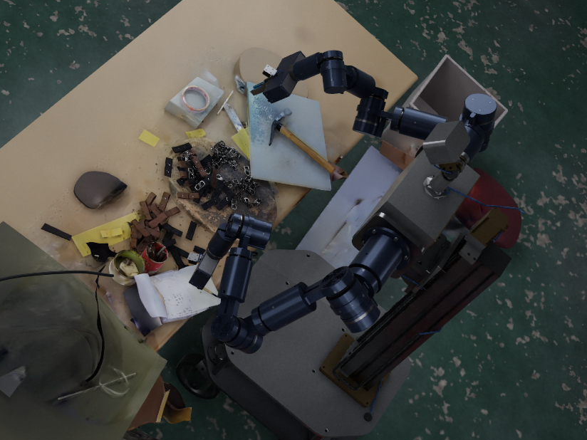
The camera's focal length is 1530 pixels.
> Could you estimate how far the surface at (x=314, y=220) is from the camera?
1) 11.56 metres 2) 5.49 metres
2
> Along the viewing direction, how far away is the pale rectangular block at (x=189, y=116)?
1) 4.52 metres 2) 7.98 metres 3) 14.09 metres 4) 24.87 metres
1
> What's the camera's distance to the long yellow sheet at (x=81, y=240)?
1) 6.91 metres 2) 4.18 metres
2
> Let me know the depth of the round wooden block at (x=212, y=217).
1) 2.95 metres 2) 4.40 metres
2
> How far is the round wooden block at (x=212, y=217) from the surface at (x=60, y=72)?
1) 0.76 metres 2) 1.20 metres
2
> If I'm looking through this camera, how far away is the surface at (x=411, y=386)?
1) 5.31 metres 2) 50.00 metres 3) 11.21 metres 4) 23.67 metres
1
> The surface at (x=338, y=76): more than 1.7 metres from the lens or not?
1) Yes 2) No
1
